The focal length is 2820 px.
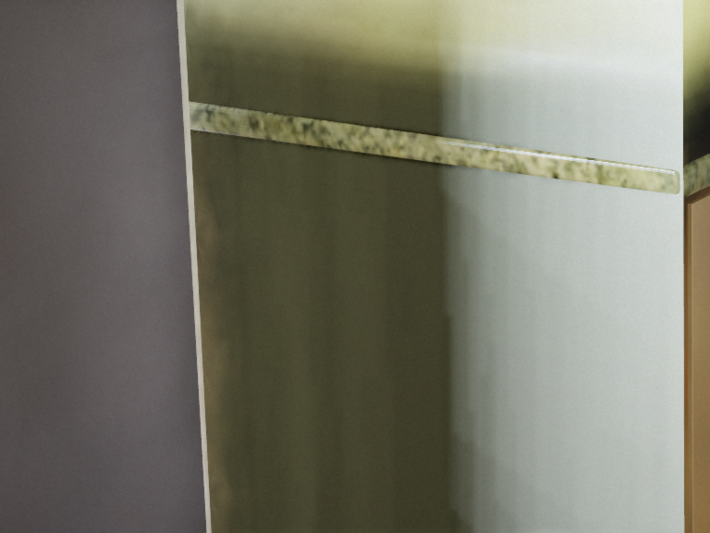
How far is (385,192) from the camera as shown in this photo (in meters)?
2.92

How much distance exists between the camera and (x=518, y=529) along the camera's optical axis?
2.93 metres

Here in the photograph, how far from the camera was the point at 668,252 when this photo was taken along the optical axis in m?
2.74

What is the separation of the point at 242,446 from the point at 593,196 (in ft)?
1.89

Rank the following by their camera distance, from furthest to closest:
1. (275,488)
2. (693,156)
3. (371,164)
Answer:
(275,488) → (371,164) → (693,156)

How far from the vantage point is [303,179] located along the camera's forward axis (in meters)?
2.98

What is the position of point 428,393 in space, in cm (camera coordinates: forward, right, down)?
(295.8, 7.7, 13.3)

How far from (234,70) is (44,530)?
1.777ft

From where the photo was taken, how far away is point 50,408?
9.138 ft

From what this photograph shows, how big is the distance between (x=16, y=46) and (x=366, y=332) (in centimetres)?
53.6

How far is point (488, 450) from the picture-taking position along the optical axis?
293.0cm

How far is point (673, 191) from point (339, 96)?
0.40 m

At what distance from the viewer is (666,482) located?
9.215 feet

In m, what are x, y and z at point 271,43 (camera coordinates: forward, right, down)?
(2.963, -0.088, -0.235)

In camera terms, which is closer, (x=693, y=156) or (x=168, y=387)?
(x=693, y=156)

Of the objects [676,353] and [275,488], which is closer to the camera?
[676,353]

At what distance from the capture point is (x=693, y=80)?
2703 millimetres

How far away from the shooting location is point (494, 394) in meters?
2.91

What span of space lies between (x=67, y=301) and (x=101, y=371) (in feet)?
0.32

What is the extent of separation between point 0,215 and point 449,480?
0.59m

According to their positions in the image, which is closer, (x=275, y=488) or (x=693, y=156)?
(x=693, y=156)

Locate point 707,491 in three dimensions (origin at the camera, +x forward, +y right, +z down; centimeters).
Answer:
(283.3, 35.4, 22.6)

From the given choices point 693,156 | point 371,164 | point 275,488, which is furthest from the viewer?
point 275,488
